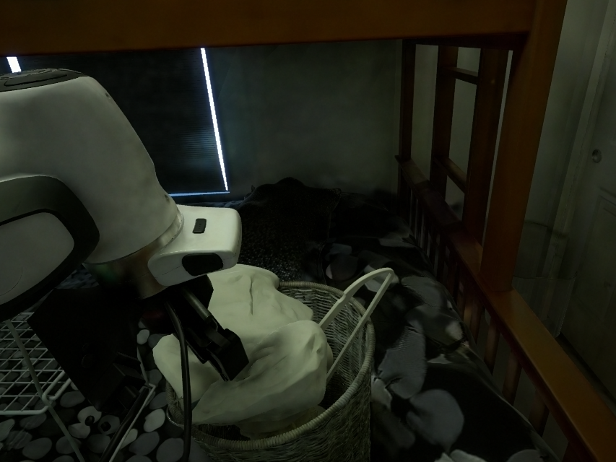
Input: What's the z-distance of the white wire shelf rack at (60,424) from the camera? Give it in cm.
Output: 64.0
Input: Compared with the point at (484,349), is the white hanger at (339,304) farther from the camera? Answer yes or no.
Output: no
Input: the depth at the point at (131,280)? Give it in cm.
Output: 32.3
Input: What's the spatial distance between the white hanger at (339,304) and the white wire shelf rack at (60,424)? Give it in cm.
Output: 51.0
